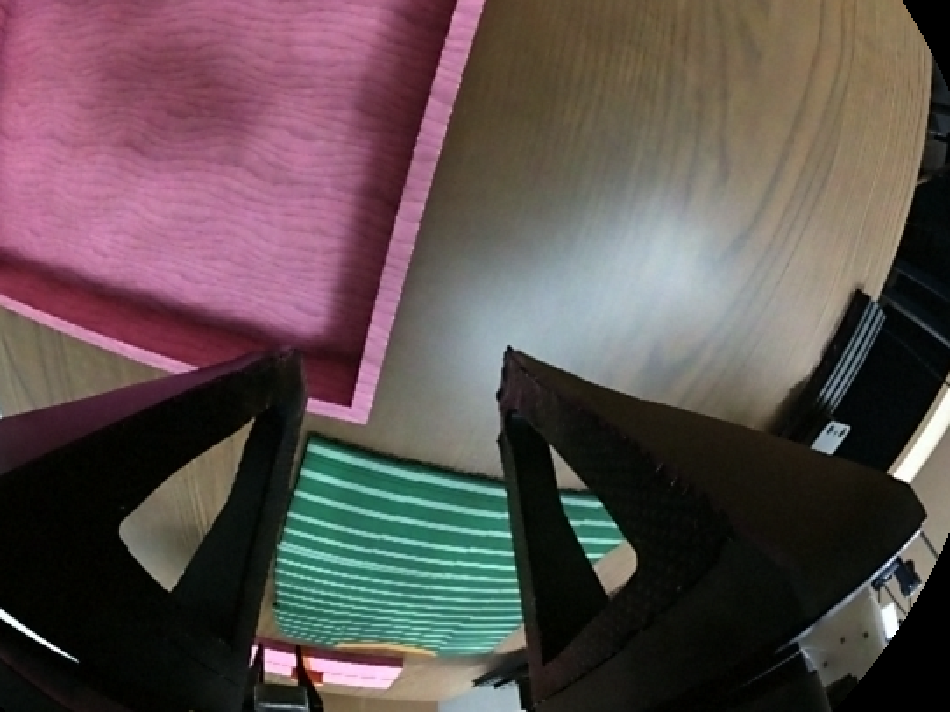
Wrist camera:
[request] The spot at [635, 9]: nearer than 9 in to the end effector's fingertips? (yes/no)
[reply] Yes.
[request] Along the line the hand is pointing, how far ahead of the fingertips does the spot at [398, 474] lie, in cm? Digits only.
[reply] 9.5
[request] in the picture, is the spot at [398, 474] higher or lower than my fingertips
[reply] Lower.
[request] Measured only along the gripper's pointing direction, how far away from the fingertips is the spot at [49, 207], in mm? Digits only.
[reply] 93
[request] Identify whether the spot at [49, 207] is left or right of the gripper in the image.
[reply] left
